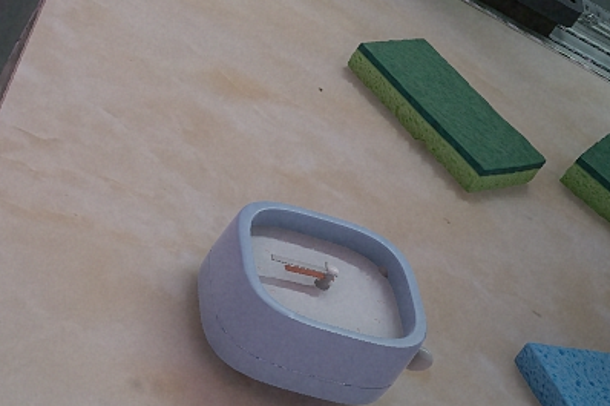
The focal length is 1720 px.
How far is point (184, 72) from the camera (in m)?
0.951
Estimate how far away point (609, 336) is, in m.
0.950
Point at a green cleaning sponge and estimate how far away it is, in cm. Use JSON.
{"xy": [452, 117], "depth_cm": 102.6}
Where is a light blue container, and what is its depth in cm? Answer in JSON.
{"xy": [265, 322], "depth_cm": 73.6}
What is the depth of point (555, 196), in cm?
105.4
